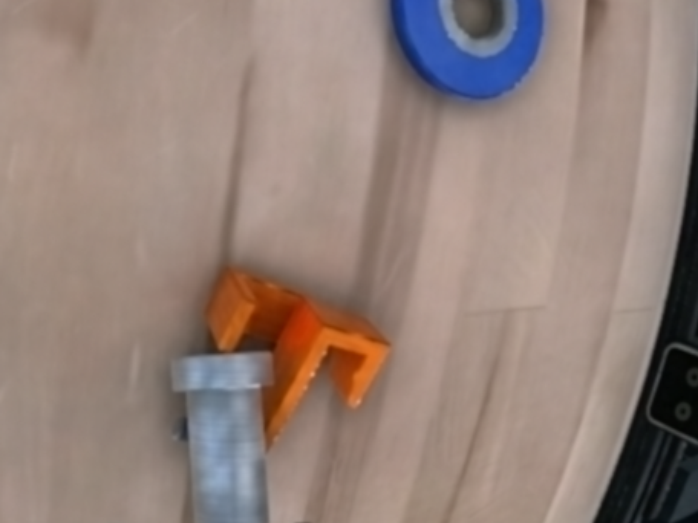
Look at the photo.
Operator: Is the sleeve at (x=234, y=399) set back farther from the camera than the blue plate at (x=504, y=55)?
A. No
B. Yes
Robot: A
Operator: Could you work out the distance between the blue plate at (x=504, y=55) and the sleeve at (x=234, y=399)?
A. 9 cm
B. 14 cm
Robot: B
Operator: The hook at (x=245, y=314) is how far from the point at (x=120, y=444)?
A. 7 cm
B. 4 cm
C. 2 cm
D. 12 cm
Robot: A
Operator: Camera distance of the hook at (x=245, y=314)?
A. 9 cm
B. 2 cm
C. 4 cm
D. 17 cm
Robot: D
Operator: How far away from the viewer does the point at (x=202, y=499) sit?
A. 17 cm
B. 36 cm
Robot: A
Operator: From the camera, how far is the point at (x=306, y=349)?
A. 28 cm
B. 18 cm
Robot: B
Operator: distance the point at (x=155, y=295) and the point at (x=306, y=349)
A. 5 cm
B. 2 cm
C. 1 cm
D. 3 cm
Robot: A
Operator: Which is closer to the camera if you compare the point at (x=268, y=242) and the point at (x=95, y=40)?
A. the point at (x=95, y=40)
B. the point at (x=268, y=242)
Robot: A
